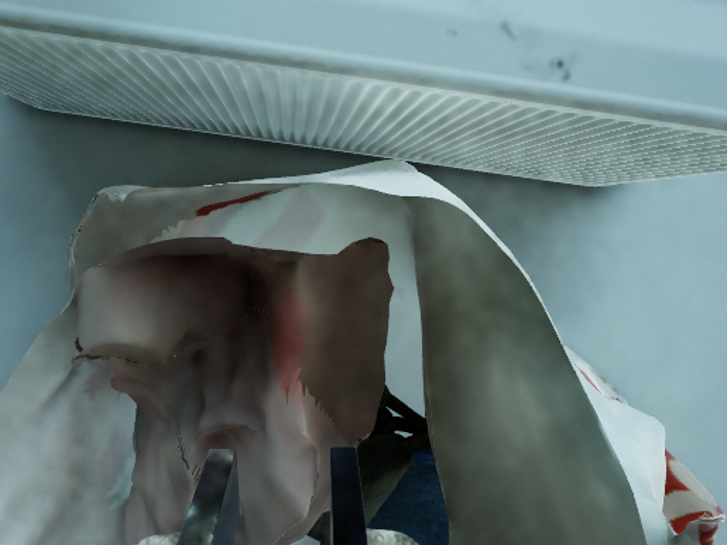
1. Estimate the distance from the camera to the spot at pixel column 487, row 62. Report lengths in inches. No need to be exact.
I'd say 6 inches.
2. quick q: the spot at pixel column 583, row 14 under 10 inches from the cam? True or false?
true
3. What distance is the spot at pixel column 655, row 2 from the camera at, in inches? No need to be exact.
About 6 inches from the camera.
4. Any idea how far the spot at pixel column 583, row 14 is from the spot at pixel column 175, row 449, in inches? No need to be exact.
About 10 inches, straight-line.
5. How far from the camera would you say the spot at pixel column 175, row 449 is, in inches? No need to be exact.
I'd say 10 inches.
